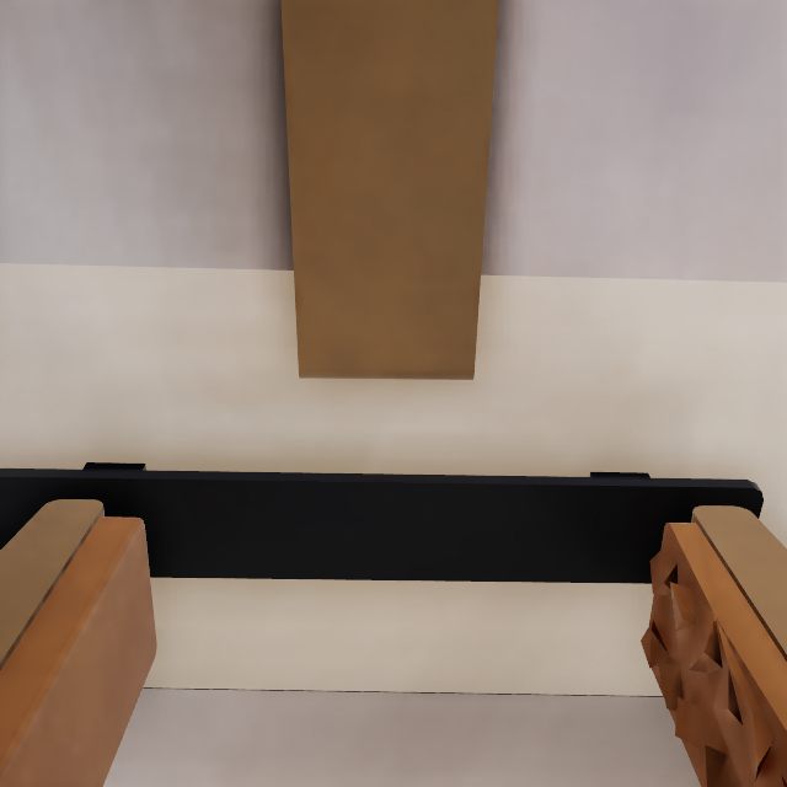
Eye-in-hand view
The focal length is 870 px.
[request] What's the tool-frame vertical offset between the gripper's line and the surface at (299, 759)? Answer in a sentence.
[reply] Relative to where the jaws point in the wrist view, the surface at (299, 759) is 0.035 metres down.
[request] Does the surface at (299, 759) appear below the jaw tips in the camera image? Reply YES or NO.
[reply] YES.
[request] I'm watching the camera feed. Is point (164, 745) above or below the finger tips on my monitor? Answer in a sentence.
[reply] In the photo, point (164, 745) is below the finger tips.
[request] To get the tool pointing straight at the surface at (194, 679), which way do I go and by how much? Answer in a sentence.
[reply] To center the surface at (194, 679) on the tool axis, the gripper moves 0.020 metres to the left and 0.021 metres down.
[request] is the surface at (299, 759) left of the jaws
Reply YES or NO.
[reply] YES
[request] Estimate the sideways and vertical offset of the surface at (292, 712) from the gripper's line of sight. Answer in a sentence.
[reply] To aim the arm at the surface at (292, 712), jog it 0.011 metres to the left and 0.026 metres down.
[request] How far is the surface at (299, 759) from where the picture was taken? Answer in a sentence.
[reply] Measured from the camera, the surface at (299, 759) is 0.096 metres away.
